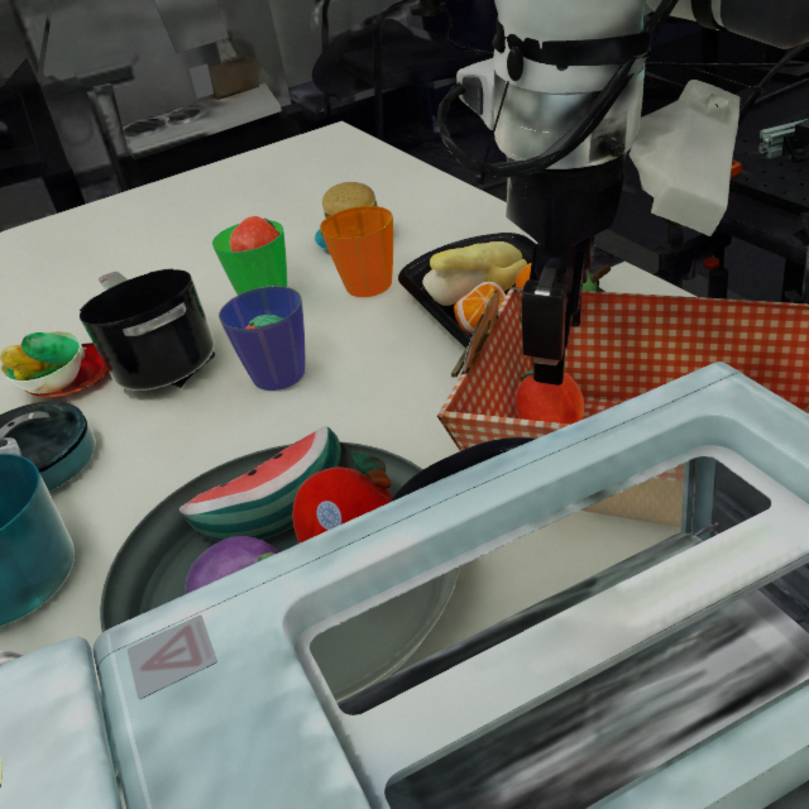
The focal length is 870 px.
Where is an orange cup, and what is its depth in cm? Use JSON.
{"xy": [359, 271], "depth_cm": 93.1}
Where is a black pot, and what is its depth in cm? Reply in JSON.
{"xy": [143, 338], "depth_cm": 81.4}
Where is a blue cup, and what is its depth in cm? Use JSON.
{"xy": [281, 363], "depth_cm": 81.2}
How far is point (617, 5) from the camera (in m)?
0.453
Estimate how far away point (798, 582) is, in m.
0.426
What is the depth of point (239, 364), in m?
0.888
